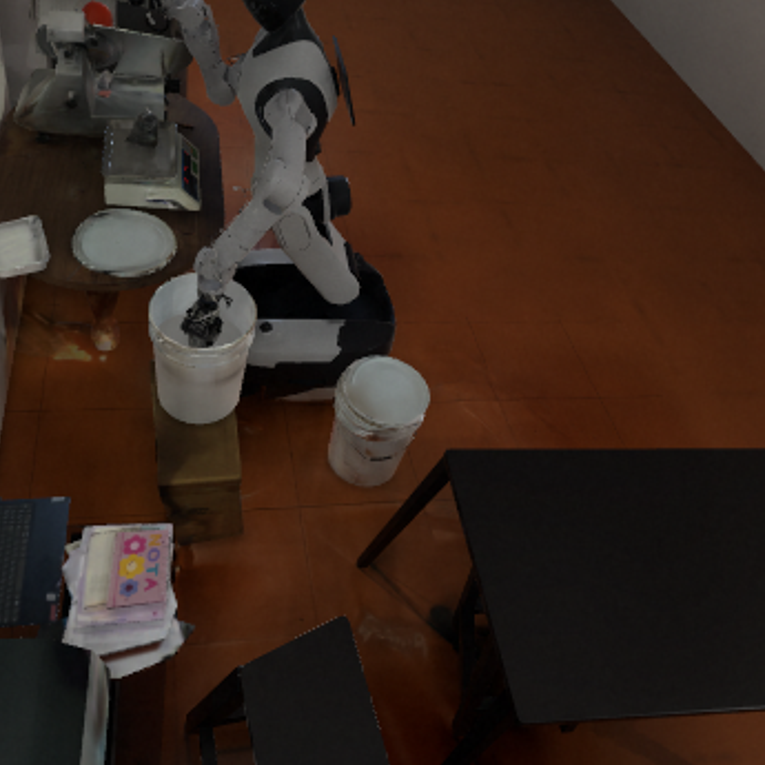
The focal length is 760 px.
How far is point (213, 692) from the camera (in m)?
1.838
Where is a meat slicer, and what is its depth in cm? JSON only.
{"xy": [76, 98], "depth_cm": 258.5}
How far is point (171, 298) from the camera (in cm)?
226.7
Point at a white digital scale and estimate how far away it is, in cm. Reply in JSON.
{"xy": [125, 194], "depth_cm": 242.9}
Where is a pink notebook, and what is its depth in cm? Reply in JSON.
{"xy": [136, 557], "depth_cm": 195.0}
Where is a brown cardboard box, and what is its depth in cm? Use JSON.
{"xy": [198, 513], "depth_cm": 236.0}
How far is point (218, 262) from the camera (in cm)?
202.8
